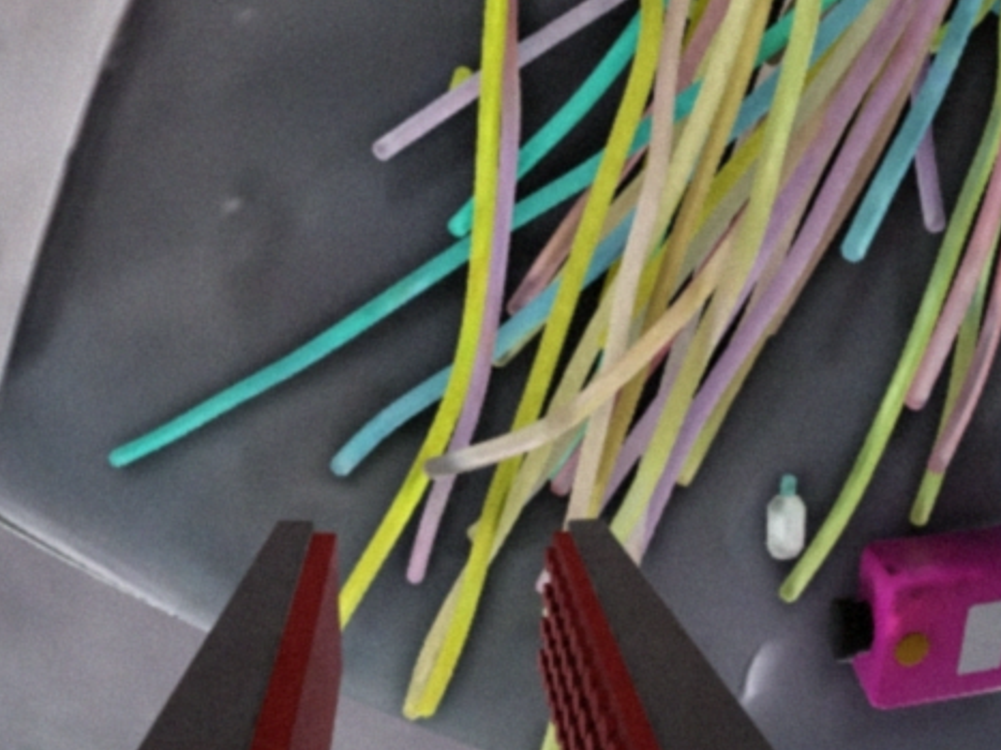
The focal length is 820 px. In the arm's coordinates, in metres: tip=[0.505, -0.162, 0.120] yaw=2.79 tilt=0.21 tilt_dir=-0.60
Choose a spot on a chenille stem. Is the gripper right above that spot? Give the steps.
Chenille stem: pixel (740, 262)
Going straight down, the gripper lands at: (529, 374)
Offset right in the picture ≈ 0.062 m
Offset up in the picture ≈ 0.039 m
Picture right, in the arm's axes = (cos(yaw), sin(yaw)) = (cos(2.79), sin(2.79)) = (-0.939, 0.344)
Picture up, in the arm's axes = (-sin(yaw), cos(yaw)) = (-0.344, -0.939)
Move = offset right · picture right + offset up · picture up = 0.062 · (-0.939, 0.344) + 0.039 · (-0.344, -0.939) = (-0.072, -0.015) m
New position = tip + move = (0.505, -0.162) + (-0.072, -0.015) = (0.433, -0.177) m
Length of the move = √((-0.072)² + (-0.015)²) = 0.074 m
Lined up (within 0.02 m)? 0.074 ≥ 0.02, so no
